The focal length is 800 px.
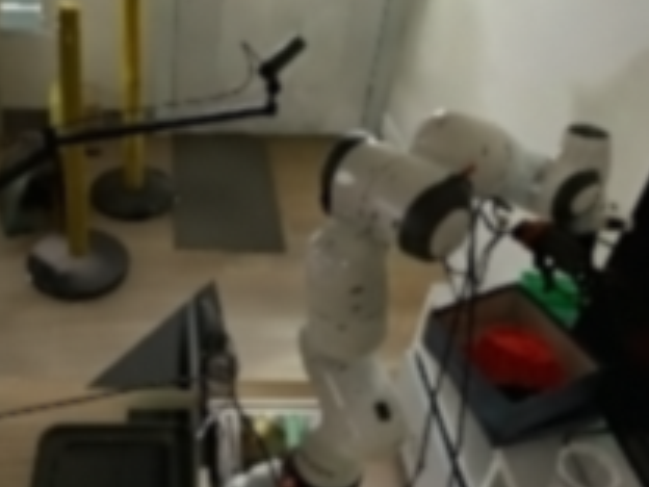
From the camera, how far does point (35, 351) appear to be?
2557 mm

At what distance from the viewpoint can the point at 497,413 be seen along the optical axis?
1759mm

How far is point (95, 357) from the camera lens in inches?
101.45

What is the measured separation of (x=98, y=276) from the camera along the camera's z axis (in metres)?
2.804

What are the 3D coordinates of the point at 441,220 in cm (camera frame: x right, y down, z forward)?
(13.5, -2.9, 94.7)

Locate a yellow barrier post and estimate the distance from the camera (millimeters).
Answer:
(88, 266), 2825 millimeters

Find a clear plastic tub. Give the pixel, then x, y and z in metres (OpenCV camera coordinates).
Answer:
(597,476), at (0.547, 0.465, 1.675)

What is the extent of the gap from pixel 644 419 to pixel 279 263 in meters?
1.620

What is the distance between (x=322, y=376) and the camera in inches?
46.43

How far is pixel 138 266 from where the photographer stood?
2944mm

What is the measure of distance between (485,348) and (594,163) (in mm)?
665

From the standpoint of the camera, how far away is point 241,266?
3.034 metres

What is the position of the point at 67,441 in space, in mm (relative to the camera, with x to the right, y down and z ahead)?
(-483, 367, 1489)

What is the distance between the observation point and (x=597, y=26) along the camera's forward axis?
2206 mm
